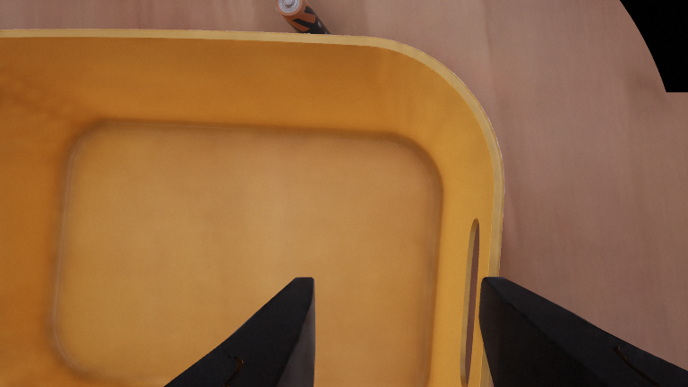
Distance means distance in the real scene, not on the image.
the point at (75, 25)–the point at (124, 241) distance = 4.1 inches
the point at (427, 162) observed depth = 8.9 inches
the point at (456, 131) camera range = 6.8 inches
the point at (124, 241) z distance from camera = 10.0 inches
